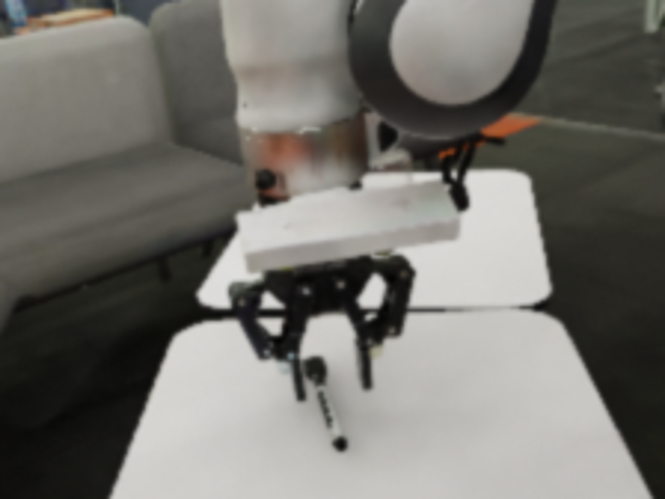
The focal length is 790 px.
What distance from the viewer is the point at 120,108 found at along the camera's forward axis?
204.7 centimetres

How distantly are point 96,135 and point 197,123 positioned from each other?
0.347m

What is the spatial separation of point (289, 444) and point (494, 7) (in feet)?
1.150

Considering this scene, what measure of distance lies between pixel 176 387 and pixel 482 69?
0.403 meters

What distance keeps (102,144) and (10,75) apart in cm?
29.8

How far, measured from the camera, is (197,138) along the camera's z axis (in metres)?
2.206

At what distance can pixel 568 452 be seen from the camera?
0.577 m

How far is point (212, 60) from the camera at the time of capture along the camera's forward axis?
225.2cm

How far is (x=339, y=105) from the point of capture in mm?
515

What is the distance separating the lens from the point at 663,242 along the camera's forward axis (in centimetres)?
235.7

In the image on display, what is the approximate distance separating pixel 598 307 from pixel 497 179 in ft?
3.478

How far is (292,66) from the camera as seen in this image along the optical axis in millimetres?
493

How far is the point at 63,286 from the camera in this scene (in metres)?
1.508

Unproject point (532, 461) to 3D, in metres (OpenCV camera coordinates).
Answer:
(0.134, 0.145, 0.570)

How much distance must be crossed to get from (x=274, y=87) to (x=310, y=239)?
4.06 inches

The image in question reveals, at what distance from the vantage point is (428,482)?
55.5cm

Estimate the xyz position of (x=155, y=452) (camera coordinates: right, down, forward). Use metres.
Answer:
(-0.137, 0.156, 0.600)

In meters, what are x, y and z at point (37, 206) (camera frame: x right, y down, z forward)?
(-0.665, -0.097, 1.707)
